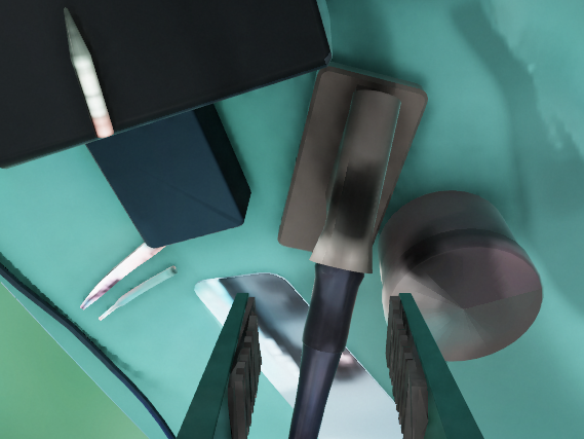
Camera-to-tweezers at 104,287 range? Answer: It's roughly 34.1 centimeters from the lens.
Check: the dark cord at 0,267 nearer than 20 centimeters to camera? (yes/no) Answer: No.
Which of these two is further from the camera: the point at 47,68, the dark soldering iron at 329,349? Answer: It would be the dark soldering iron at 329,349.
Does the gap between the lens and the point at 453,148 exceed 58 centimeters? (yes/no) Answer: No.
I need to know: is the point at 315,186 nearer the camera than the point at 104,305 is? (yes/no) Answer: Yes.
